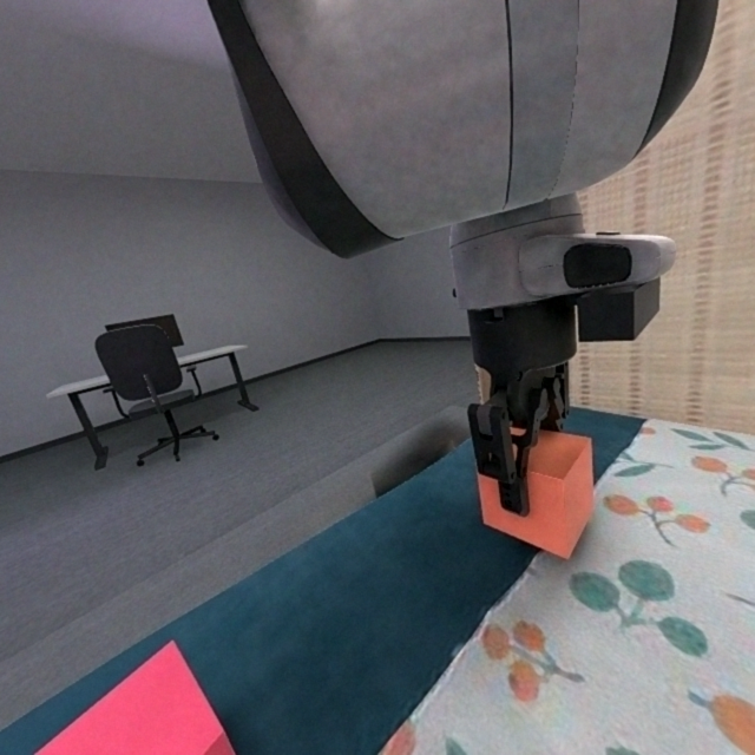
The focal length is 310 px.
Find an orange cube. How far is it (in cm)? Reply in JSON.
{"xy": [555, 453], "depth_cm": 25.5}
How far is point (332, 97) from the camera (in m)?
0.11
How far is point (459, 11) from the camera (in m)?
0.10
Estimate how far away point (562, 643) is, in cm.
20.5
